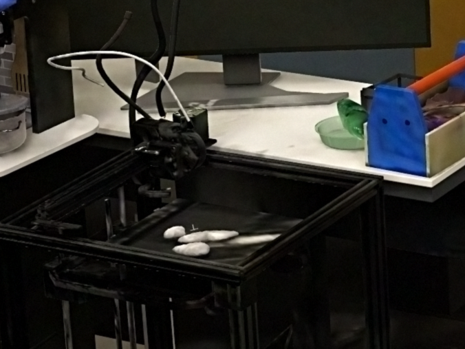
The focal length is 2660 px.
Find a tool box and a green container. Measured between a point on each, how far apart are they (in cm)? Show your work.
Tool box: pixel (420, 124), depth ≈ 384.3 cm
Green container: pixel (334, 129), depth ≈ 406.5 cm
Difference in the image plane ≈ 12.2 cm
Depth difference = 406.5 - 384.3 = 22.2 cm
Distance = √(difference in the image plane² + depth difference²) = √(12.2² + 22.2²) = 25.3 cm
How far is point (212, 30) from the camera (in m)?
4.23
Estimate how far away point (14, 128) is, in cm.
389.2
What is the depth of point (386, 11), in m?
4.21
